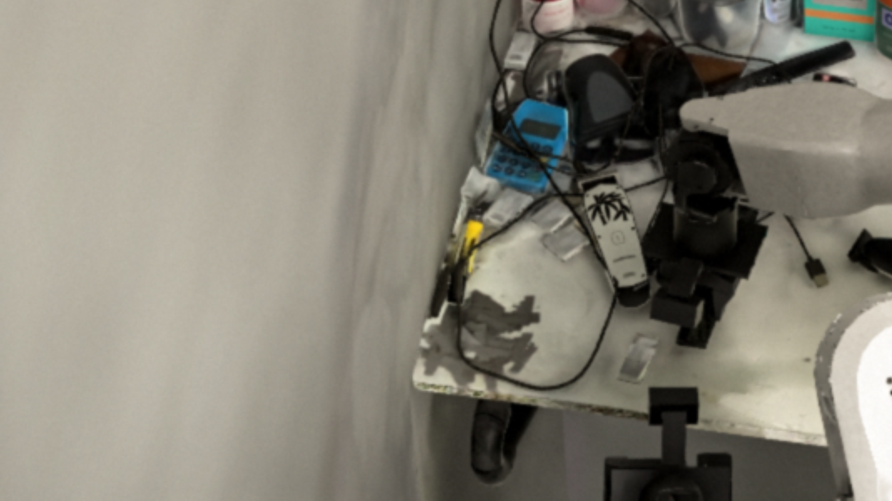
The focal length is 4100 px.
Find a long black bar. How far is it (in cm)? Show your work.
Position in the image: (826, 55)
Edge pixels: (783, 71), (853, 48)
Apparent size = sqrt((853 - 783)**2 + (71 - 48)**2) = 74 px
Physical size ~ 7.6 cm
Depth = focal length * physical size / apparent size = 4100 * 7.6 / 74 = 421.1 cm
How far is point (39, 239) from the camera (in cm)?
257.3
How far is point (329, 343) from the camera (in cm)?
343.0
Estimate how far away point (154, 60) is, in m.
2.781
